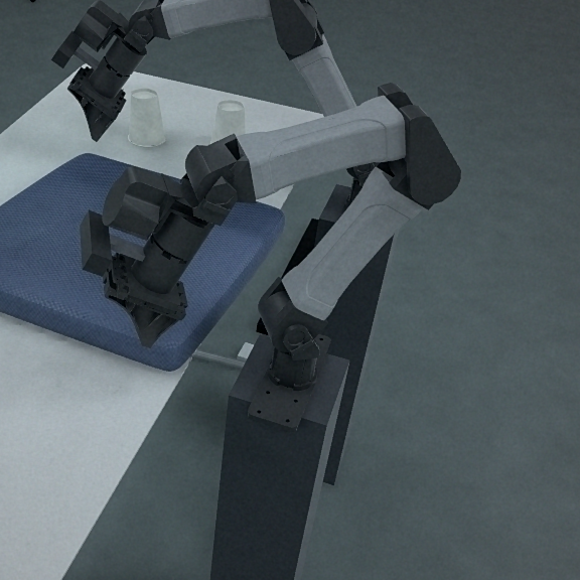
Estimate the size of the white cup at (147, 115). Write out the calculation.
True size ≈ 11.8 cm
Endpoints: (147, 87), (147, 146)
Apparent size = 146 - 87 = 59 px
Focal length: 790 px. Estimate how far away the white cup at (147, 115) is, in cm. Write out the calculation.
Distance from the camera = focal length × true size / apparent size = 790 × 11.8 / 59 = 158.0 cm
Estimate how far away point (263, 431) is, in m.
1.105
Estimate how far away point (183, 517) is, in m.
1.770
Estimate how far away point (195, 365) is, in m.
2.164
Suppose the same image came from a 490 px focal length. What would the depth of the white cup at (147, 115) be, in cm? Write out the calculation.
Distance from the camera = focal length × true size / apparent size = 490 × 11.8 / 59 = 98.0 cm
